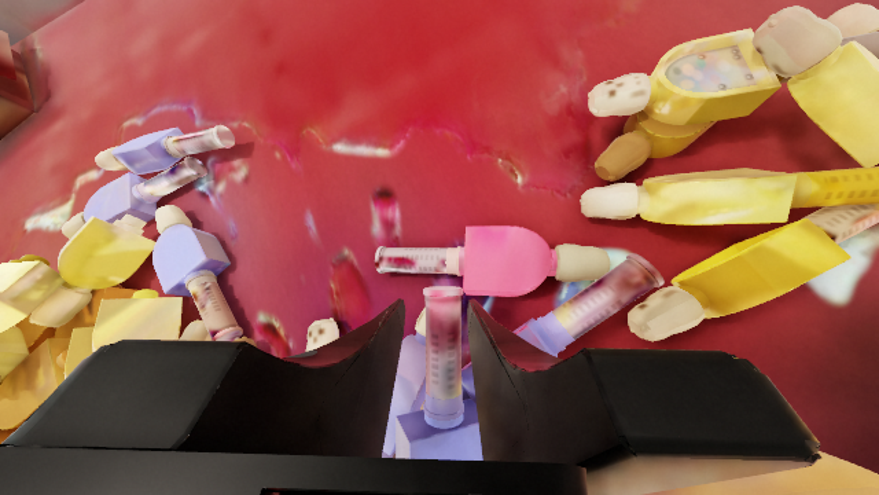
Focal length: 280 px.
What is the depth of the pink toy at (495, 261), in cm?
20.5
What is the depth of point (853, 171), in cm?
15.2
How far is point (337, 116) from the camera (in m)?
0.310
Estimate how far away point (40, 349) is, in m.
0.230
